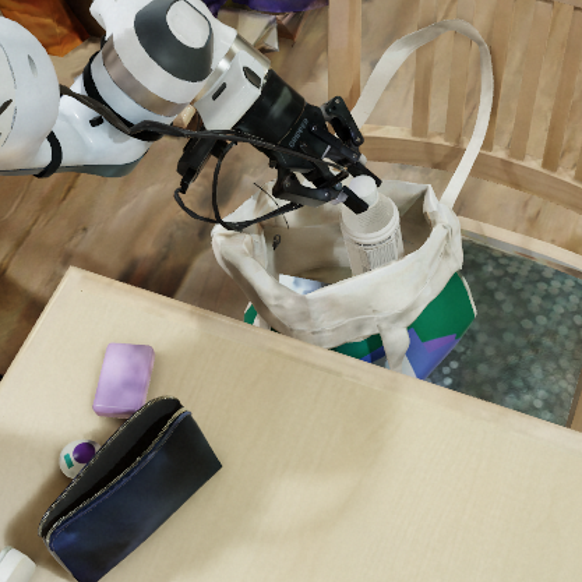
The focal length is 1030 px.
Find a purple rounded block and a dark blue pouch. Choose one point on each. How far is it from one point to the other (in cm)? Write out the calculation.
Purple rounded block: at (130, 384), depth ~ 102.4 cm
Dark blue pouch: at (80, 518), depth ~ 87.2 cm
Offset in the image plane ~ 10.4 cm
Depth offset = 102.4 - 87.2 = 15.2 cm
Distance = sqrt(offset in the image plane**2 + depth offset**2) = sqrt(10.4**2 + 15.2**2) = 18.4 cm
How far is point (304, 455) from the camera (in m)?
0.983
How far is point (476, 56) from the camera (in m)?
2.209
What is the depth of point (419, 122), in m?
1.404
